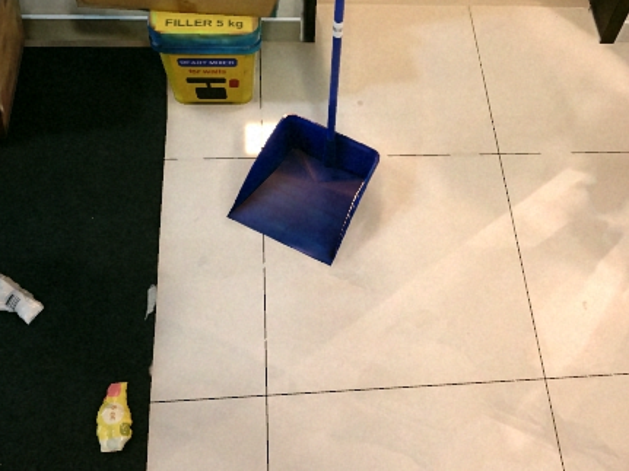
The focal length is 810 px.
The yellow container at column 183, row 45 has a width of 0.2 m.
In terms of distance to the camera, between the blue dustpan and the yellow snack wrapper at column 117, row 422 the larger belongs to the blue dustpan.
